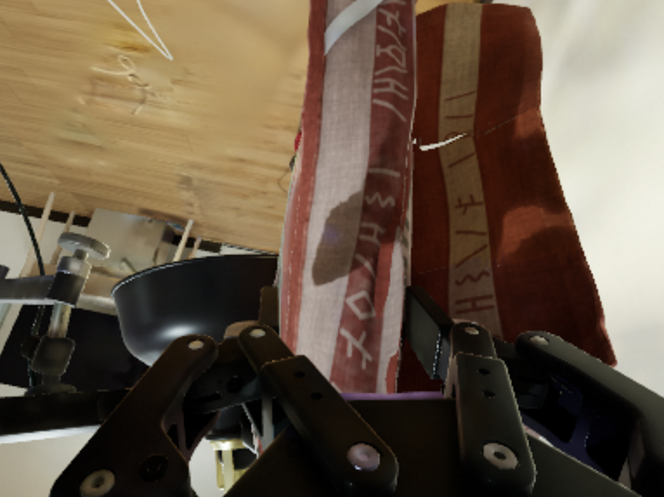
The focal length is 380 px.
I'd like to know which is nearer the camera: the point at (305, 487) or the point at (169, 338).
the point at (305, 487)
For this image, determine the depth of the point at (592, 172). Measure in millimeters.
588 millimeters
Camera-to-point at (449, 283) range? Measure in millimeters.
217 millimeters
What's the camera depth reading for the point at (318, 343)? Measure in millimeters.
171 millimeters
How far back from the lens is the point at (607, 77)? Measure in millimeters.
599 millimeters
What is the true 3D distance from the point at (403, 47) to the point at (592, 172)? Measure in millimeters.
492 millimeters
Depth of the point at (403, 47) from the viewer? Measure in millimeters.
214 millimeters
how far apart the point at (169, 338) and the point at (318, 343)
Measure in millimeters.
151 millimeters
